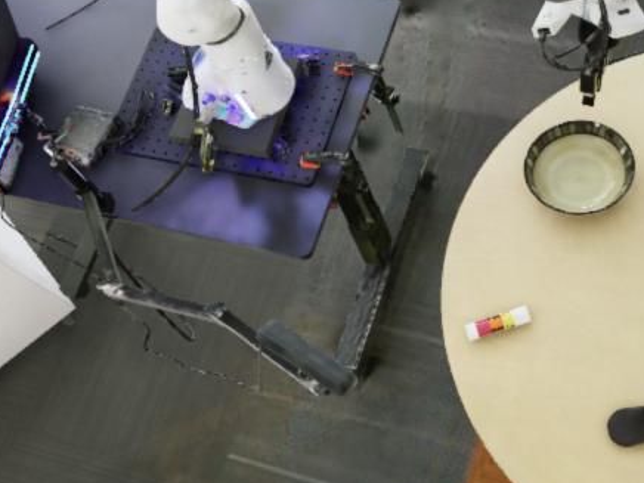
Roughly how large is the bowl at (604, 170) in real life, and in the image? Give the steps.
Physical span ≈ 20.2 cm
Opposite edges: (523, 167), (635, 167)
Apparent span = 635 - 523 = 112 px
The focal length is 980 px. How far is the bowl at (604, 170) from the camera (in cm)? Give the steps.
Distance = focal length × physical span / apparent span = 980 × 20.2 / 112 = 176.8 cm
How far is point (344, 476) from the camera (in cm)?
245.2
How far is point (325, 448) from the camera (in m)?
2.489
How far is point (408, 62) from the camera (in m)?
2.906
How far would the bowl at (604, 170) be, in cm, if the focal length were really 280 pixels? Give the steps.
Distance = focal length × physical span / apparent span = 280 × 20.2 / 112 = 50.5 cm
